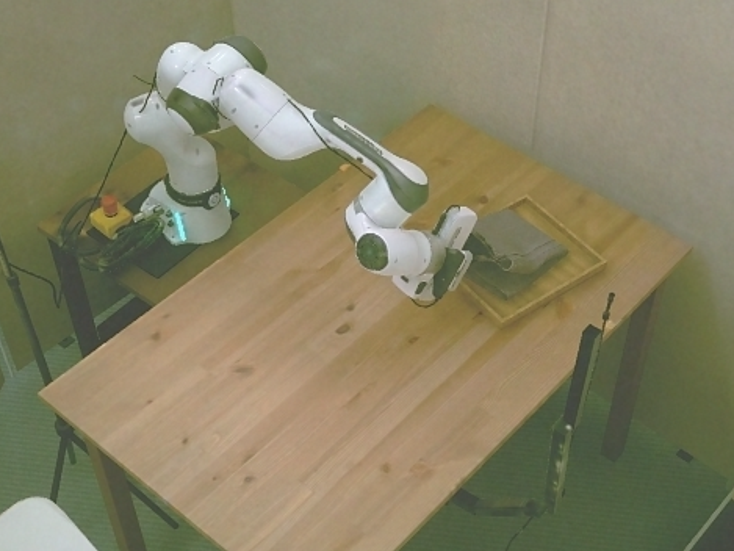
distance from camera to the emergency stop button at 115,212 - 2.8 meters
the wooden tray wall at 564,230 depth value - 2.6 meters
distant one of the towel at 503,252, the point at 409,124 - the point at 409,124
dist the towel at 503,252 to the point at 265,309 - 0.5 meters
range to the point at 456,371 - 2.3 meters
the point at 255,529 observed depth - 2.1 meters
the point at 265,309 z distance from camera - 2.5 meters
